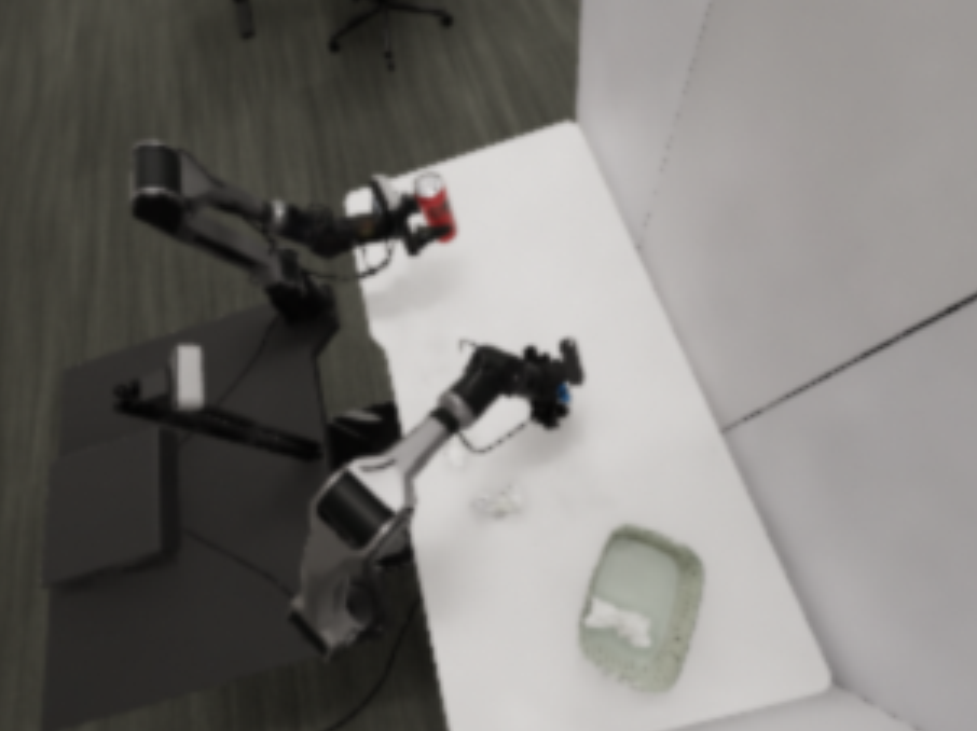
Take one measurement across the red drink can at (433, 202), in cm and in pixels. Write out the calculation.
Physical size ≈ 14.4 cm
Edges: (423, 171), (447, 242)
Apparent size = √((447 − 423)² + (242 − 171)²) = 75 px
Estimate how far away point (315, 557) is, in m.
0.53
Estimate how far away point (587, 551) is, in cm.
83.4
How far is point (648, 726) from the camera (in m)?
0.74
